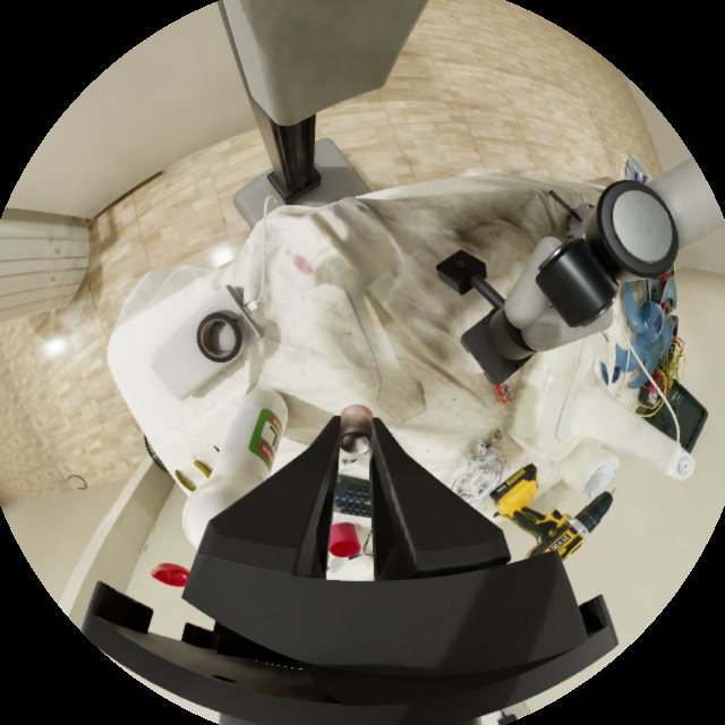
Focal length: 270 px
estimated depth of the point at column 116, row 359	10.7 in
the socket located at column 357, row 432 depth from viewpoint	4.1 in
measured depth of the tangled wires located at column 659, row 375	19.0 in
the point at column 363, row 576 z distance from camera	19.4 in
